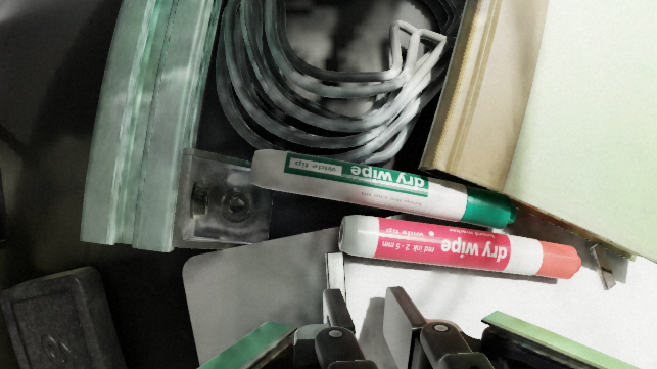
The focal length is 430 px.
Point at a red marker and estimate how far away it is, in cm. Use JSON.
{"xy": [501, 258], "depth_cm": 17.0}
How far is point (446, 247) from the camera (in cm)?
16.9
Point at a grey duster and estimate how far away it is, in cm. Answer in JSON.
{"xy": [49, 354], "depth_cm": 18.2}
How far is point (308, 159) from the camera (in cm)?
17.5
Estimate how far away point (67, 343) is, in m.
0.183
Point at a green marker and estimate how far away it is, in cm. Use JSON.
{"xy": [333, 187], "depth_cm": 17.4}
